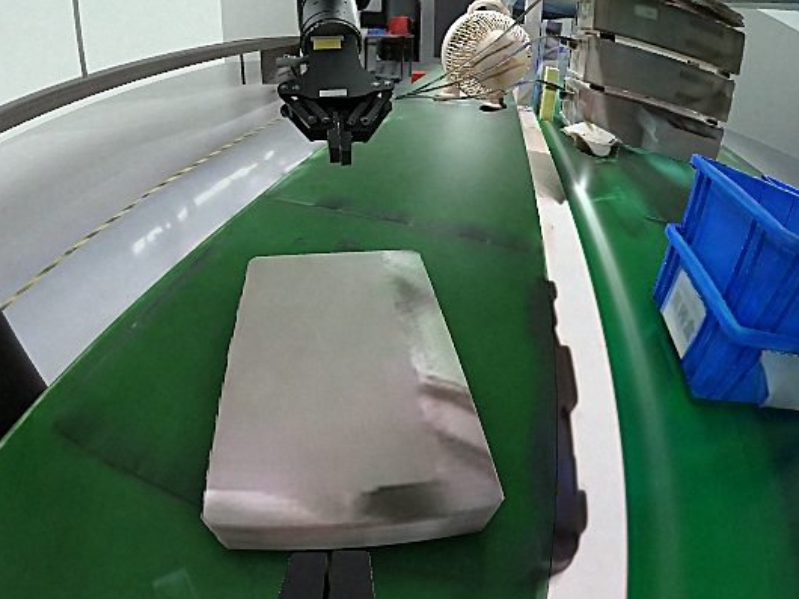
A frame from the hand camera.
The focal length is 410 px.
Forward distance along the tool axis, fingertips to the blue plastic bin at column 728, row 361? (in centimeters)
~9.8 centimeters
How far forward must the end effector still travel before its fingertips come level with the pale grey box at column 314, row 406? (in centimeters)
~10.4 centimeters
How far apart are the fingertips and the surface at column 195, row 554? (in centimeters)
~11.0 centimeters
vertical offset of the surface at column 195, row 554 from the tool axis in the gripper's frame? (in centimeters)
5.9 centimeters down
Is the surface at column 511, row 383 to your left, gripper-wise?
nope
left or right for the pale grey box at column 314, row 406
left
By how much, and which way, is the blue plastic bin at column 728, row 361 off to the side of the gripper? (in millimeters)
230 millimeters right
